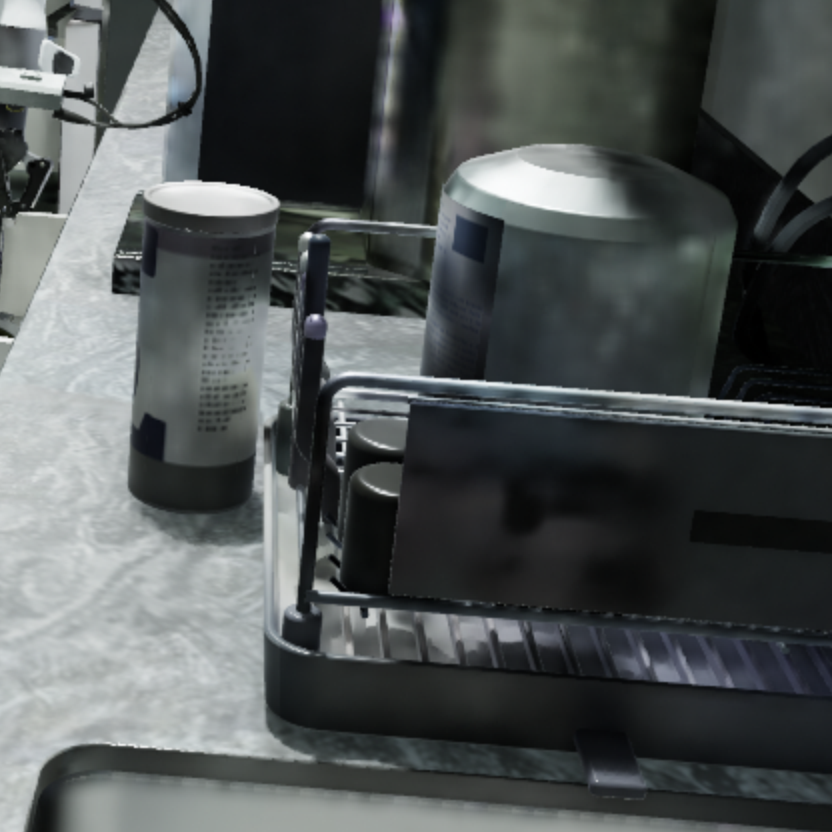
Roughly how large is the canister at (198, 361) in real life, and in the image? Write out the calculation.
Physical size ≈ 16.7 cm
Edges: (187, 513), (209, 232)
Size in pixels = √((209 - 187)² + (513 - 232)²) = 282 px
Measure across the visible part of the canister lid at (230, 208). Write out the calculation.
Physical size ≈ 7.7 cm
Edges: (142, 201), (279, 212)
Size in pixels = √((279 - 142)² + (212 - 201)²) = 137 px
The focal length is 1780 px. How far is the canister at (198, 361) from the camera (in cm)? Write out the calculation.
Distance from the camera = focal length × physical size / size in pixels = 1780 × 16.7 / 282 = 105.4 cm
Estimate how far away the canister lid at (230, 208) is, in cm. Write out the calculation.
Distance from the camera = focal length × physical size / size in pixels = 1780 × 7.7 / 137 = 100.0 cm
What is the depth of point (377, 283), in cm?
140.4
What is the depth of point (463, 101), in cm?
135.8
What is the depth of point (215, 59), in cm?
170.9
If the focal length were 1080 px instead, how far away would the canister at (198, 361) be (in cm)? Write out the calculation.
Distance from the camera = focal length × physical size / size in pixels = 1080 × 16.7 / 282 = 64.0 cm
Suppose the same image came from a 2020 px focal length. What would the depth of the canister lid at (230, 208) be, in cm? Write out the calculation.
Distance from the camera = focal length × physical size / size in pixels = 2020 × 7.7 / 137 = 113.5 cm
